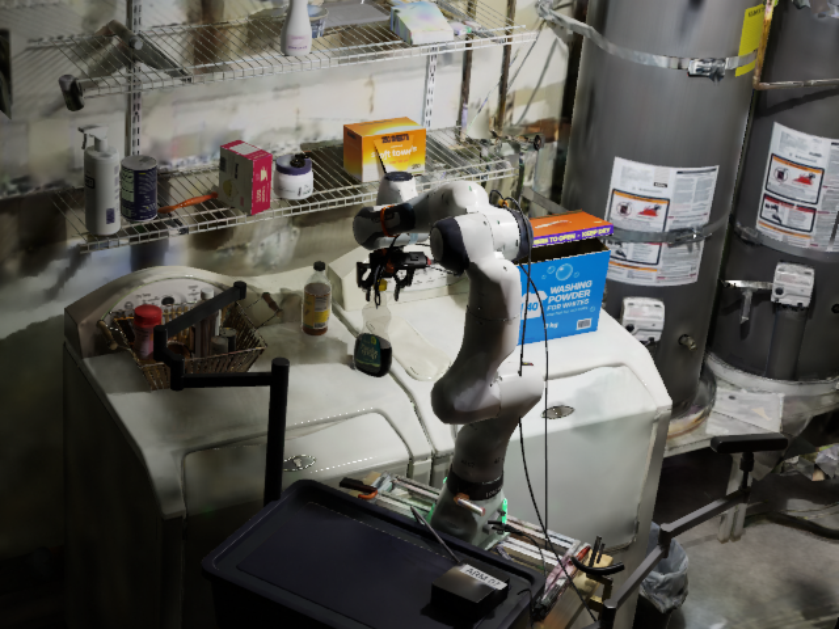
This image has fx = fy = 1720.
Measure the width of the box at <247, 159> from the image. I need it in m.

0.13

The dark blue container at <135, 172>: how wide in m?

0.09

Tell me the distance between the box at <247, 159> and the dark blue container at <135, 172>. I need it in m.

0.27

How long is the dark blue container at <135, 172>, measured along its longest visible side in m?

0.16

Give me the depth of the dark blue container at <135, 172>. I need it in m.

4.05

